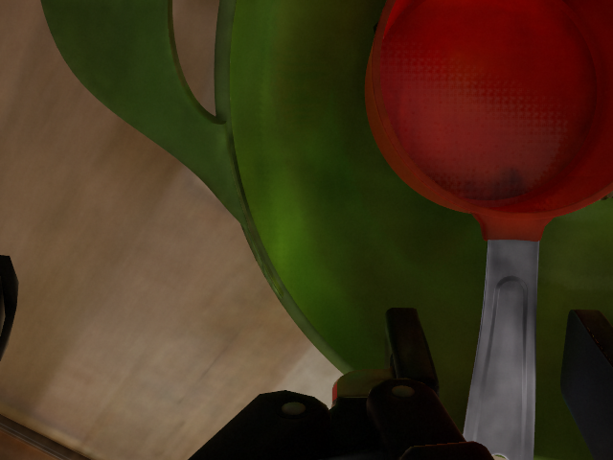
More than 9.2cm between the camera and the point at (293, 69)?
Yes
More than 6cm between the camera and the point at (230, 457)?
Yes
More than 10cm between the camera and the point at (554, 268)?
Yes
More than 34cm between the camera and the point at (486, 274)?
No
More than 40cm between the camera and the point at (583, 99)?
No
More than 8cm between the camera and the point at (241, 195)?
Yes
